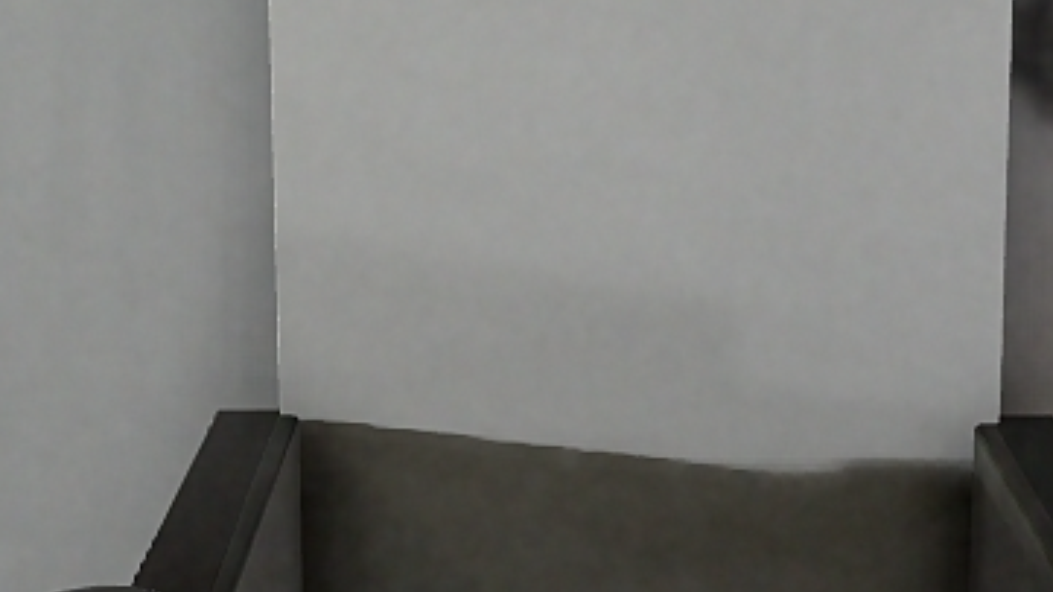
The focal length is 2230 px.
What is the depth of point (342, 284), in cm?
16.6
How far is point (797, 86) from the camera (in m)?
0.163
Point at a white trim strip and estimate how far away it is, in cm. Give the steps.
Pixel: (628, 77)
Opposite edges: (274, 167), (1006, 167)
Apparent size = 1006 - 274 = 732 px
Actual size ≈ 5.4 cm
Distance = focal length · actual size / apparent size = 2230 · 5.4 / 732 = 16.5 cm
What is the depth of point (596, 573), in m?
0.169
